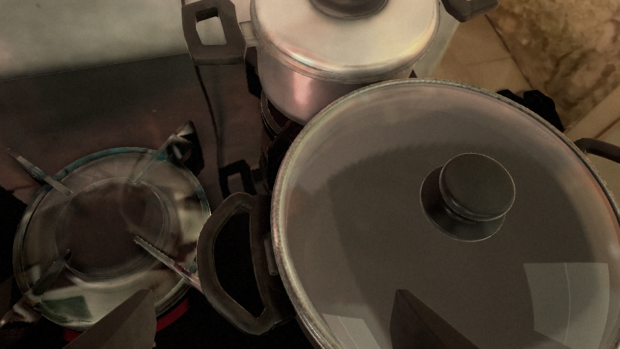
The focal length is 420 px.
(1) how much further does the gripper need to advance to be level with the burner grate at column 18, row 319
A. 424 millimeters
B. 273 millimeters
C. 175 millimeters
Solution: C.
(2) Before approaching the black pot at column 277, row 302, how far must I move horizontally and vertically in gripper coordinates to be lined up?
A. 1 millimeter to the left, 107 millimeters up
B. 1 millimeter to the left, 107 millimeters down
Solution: B.
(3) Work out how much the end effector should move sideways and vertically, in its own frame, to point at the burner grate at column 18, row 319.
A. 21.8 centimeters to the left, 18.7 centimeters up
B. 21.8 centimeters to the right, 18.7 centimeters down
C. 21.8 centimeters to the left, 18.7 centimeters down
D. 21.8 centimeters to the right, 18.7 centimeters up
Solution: C.
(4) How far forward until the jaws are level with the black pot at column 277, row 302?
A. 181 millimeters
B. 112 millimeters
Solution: B.
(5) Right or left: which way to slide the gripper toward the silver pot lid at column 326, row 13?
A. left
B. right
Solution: B.
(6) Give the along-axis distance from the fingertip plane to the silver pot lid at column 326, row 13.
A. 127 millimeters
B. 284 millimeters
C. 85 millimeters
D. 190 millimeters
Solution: B.
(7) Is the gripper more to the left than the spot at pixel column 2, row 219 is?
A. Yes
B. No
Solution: B.
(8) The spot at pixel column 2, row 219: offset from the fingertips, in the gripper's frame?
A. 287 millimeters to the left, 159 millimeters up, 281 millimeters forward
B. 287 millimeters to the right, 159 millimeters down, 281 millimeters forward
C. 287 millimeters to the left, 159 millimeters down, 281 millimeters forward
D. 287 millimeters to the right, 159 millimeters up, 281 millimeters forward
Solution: C.
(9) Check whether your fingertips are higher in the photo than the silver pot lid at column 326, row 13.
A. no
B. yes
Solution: A.
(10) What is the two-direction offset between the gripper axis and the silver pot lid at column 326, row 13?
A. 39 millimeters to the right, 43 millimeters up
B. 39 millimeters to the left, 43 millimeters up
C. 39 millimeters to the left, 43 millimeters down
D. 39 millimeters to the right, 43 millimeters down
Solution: A.
